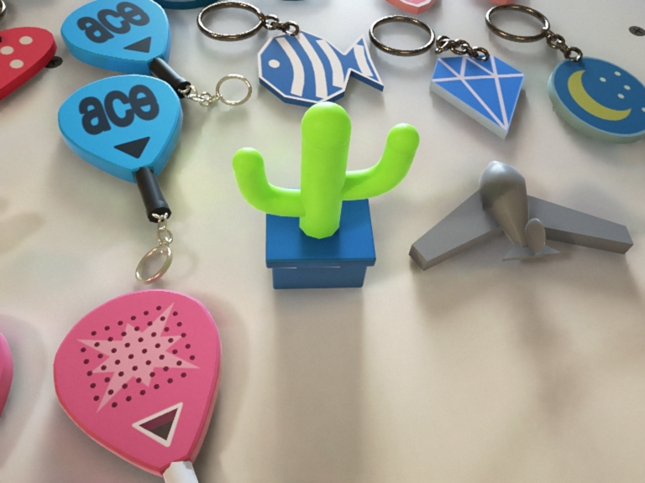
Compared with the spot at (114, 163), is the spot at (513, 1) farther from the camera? yes
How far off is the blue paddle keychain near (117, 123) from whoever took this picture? 19 cm
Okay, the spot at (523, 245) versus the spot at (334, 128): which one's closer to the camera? the spot at (334, 128)
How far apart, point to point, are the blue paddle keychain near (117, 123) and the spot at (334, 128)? 10 cm
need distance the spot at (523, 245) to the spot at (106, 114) 15 cm
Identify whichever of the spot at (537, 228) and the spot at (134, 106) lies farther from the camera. the spot at (134, 106)
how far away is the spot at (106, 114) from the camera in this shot 19 cm
